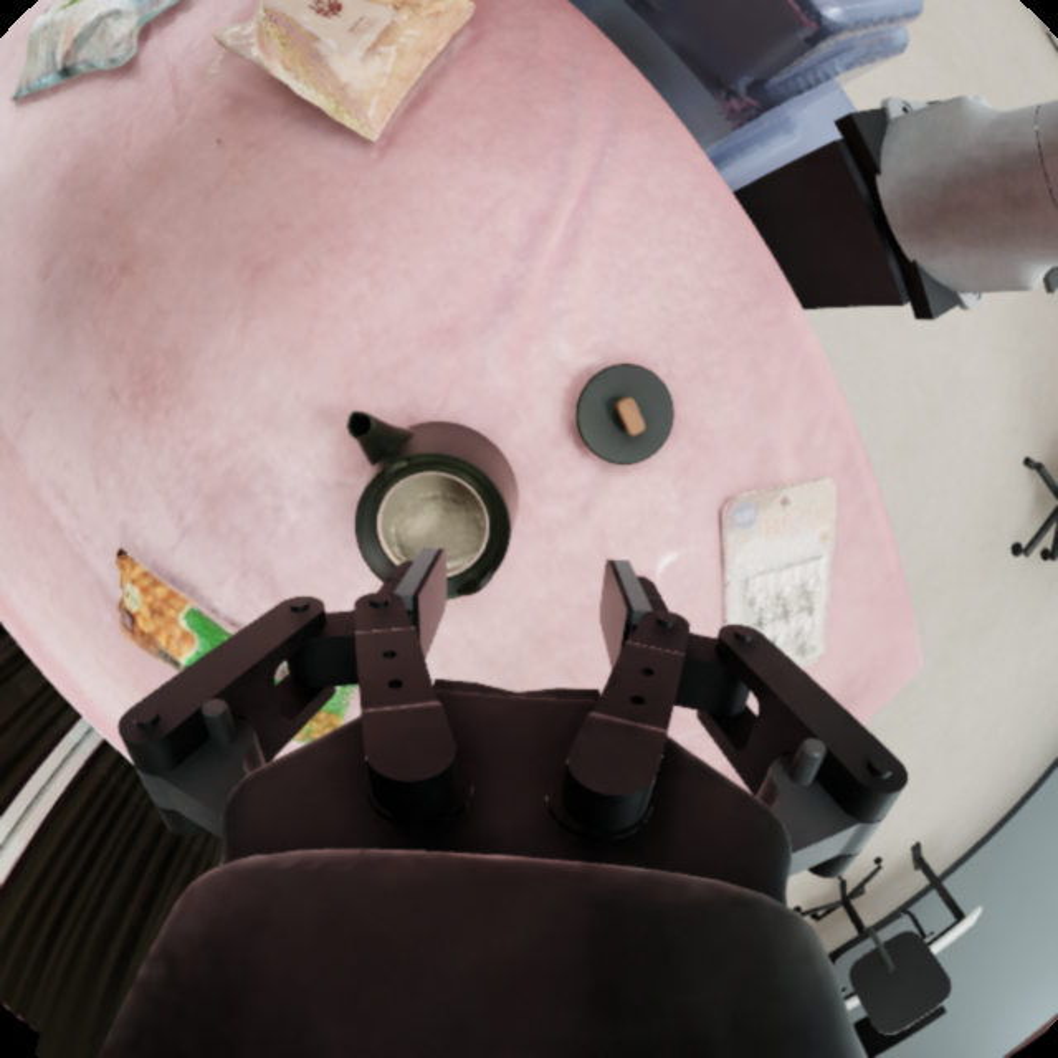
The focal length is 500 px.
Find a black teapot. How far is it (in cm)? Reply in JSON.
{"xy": [404, 506], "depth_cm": 29.7}
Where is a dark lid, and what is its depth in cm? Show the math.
Position in the image: (607, 405)
Opposite edges: (589, 449), (660, 378)
Apparent size = sqrt((660 - 589)^2 + (449 - 378)^2) = 100 px
True size ≈ 6.0 cm
Distance = focal length * true size / apparent size = 500 * 6.0 / 100 = 30.0 cm
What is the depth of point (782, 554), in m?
0.339
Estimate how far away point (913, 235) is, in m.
0.238
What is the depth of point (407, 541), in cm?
30.4
